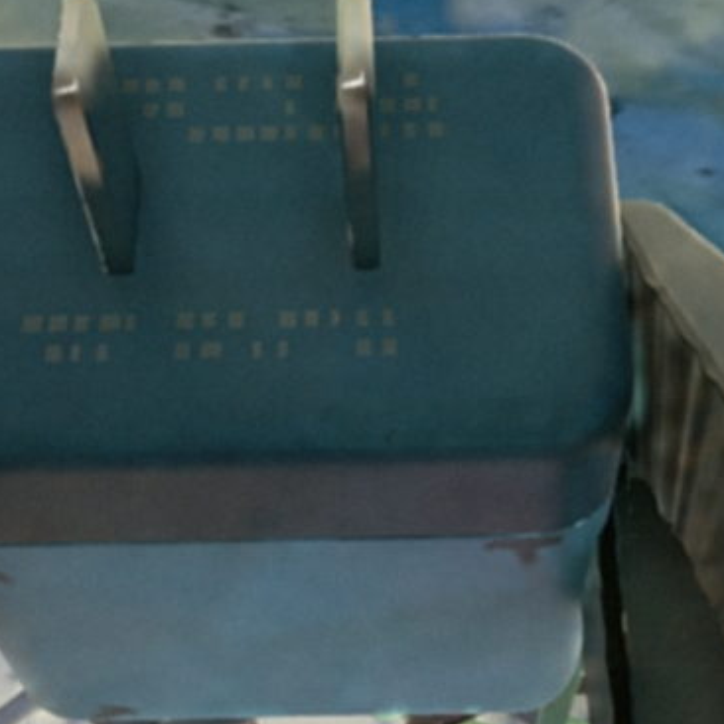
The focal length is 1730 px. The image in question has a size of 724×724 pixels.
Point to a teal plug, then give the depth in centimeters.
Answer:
(217, 360), 8.7 centimeters

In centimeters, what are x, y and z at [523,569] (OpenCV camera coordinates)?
(0.9, 1.2, 9.8)

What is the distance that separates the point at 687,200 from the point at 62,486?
0.128m

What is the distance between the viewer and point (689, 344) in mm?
74

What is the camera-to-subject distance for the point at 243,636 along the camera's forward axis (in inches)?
4.24

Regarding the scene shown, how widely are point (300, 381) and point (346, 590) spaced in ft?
0.064

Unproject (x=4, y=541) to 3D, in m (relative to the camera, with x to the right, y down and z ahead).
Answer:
(-0.019, 0.010, 0.094)

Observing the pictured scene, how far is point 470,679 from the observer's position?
115 millimetres

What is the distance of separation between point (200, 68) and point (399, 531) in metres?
0.028

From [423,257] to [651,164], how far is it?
11.1cm

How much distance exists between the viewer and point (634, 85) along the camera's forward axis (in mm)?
182

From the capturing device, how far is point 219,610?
0.340ft

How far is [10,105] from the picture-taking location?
95mm

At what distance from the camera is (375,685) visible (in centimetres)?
11.6

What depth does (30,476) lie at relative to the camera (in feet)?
0.285
